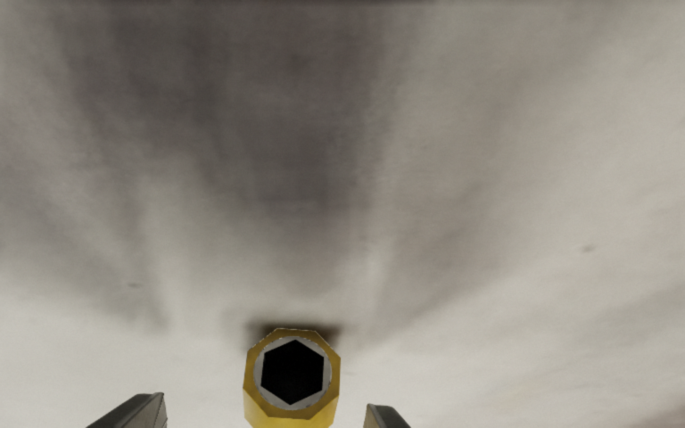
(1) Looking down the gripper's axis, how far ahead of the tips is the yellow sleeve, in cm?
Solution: 1.2 centimetres
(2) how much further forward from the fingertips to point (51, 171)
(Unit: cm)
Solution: 0.7 centimetres
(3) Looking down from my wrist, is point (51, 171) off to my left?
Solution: yes
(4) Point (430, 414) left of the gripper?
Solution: no
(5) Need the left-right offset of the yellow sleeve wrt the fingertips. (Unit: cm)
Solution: 0.5 centimetres right
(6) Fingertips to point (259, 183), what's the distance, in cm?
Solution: 4.9 centimetres
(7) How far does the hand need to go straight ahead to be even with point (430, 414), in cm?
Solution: 2.6 centimetres
